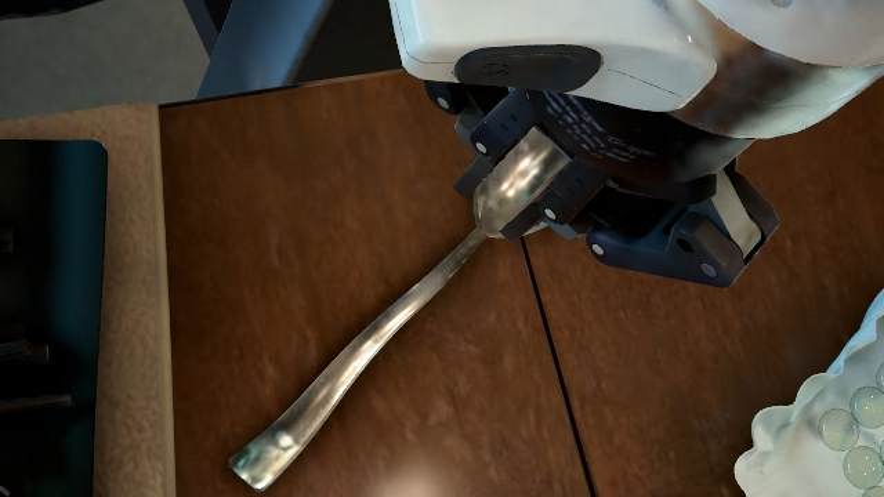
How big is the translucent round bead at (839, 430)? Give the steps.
Physical size ~ 1.8 cm
Endpoints: (823, 414), (854, 445)
Apparent size = sqrt((854 - 823)**2 + (445 - 414)**2) = 44 px
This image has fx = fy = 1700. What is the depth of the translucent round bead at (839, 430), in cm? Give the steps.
Distance from the camera = focal length * physical size / apparent size = 1700 * 1.8 / 44 = 69.5 cm
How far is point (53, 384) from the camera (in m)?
0.62
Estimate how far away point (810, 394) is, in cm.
68.0
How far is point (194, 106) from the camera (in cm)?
68.1
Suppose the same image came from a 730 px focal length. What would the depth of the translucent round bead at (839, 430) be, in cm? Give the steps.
Distance from the camera = focal length * physical size / apparent size = 730 * 1.8 / 44 = 29.9 cm
